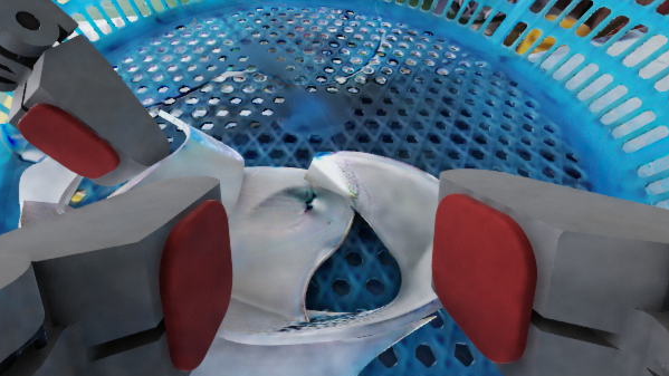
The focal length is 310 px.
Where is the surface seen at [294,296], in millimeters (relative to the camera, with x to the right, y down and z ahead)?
(-17, 45, 128)

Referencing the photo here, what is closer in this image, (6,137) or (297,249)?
(297,249)

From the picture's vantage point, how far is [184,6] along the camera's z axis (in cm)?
29.3

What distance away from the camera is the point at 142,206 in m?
0.061

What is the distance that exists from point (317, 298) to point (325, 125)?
4.57 inches

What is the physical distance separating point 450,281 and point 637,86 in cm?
24.1

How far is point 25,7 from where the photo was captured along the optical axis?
8.5 cm

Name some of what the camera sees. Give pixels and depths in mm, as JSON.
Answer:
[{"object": "blue mesh basket", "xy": [584, 129], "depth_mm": 239}]

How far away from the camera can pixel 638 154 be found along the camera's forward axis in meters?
0.210

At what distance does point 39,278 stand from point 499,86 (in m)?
0.301

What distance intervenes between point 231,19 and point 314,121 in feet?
0.559

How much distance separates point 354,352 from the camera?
10.3 cm

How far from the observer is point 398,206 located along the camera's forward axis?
143 mm

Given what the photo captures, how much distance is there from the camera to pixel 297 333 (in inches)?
3.97

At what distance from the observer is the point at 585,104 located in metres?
0.248

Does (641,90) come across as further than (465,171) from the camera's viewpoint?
Yes

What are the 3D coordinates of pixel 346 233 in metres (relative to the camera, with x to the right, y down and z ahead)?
(0.005, 0.023, 0.159)

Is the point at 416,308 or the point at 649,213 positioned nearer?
the point at 649,213
